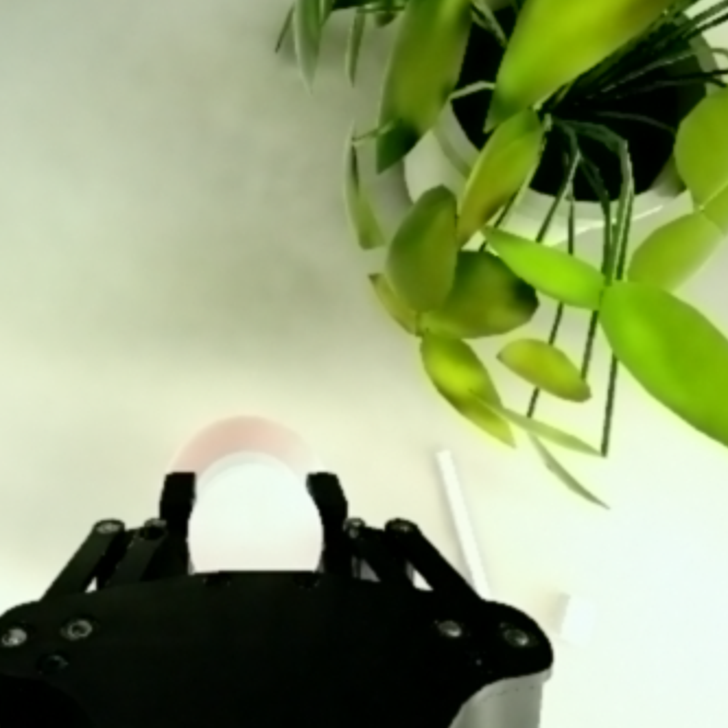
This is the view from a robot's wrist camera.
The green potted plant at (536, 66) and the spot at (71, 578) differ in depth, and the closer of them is the spot at (71, 578).
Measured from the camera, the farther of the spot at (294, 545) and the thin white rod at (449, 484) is the thin white rod at (449, 484).
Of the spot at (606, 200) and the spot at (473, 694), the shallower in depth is the spot at (473, 694).
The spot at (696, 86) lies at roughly 37.4 cm from the camera.
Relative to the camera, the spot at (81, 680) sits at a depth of 9.5 cm.
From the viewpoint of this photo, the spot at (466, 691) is 10.5 cm away.
